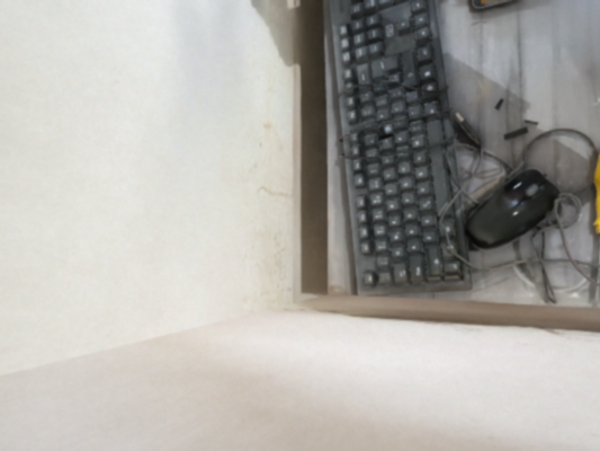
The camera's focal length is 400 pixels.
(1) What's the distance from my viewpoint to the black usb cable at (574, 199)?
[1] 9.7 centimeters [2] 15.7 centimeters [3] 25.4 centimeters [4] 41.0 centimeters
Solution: 4
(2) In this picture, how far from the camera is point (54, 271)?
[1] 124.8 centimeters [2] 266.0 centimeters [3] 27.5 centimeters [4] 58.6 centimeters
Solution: 3
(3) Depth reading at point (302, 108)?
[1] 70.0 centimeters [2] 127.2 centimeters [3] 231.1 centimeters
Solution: 1
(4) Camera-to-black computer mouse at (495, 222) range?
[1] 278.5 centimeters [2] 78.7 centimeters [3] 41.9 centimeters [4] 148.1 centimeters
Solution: 3
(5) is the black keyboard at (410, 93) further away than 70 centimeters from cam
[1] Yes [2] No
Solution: 2
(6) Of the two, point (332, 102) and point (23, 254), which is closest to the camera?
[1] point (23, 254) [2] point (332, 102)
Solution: 1
